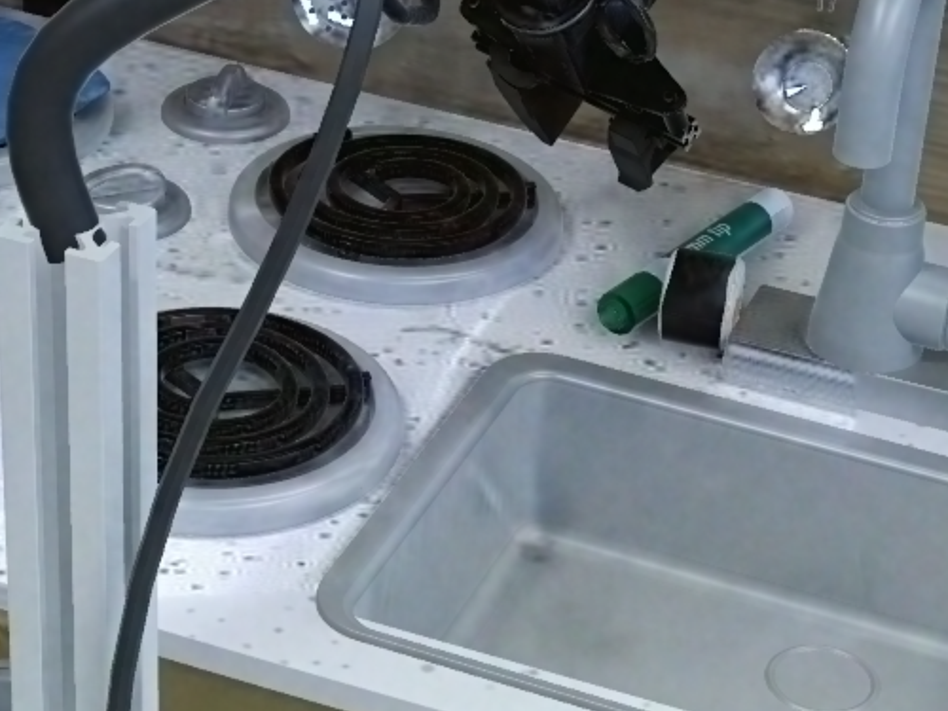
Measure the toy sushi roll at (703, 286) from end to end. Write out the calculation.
True size ≈ 3.5 cm
Edge pixels: (693, 346), (709, 252)
Size in the image = sqrt((709 - 693)^2 + (346 - 252)^2) = 95 px
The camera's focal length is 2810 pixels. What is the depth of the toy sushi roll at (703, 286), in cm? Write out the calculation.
Distance = focal length * true size / size in the image = 2810 * 3.5 / 95 = 103.5 cm
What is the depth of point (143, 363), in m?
0.476
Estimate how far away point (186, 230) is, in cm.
110.7
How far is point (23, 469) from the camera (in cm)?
47.8
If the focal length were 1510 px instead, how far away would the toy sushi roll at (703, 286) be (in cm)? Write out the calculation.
Distance = focal length * true size / size in the image = 1510 * 3.5 / 95 = 55.6 cm
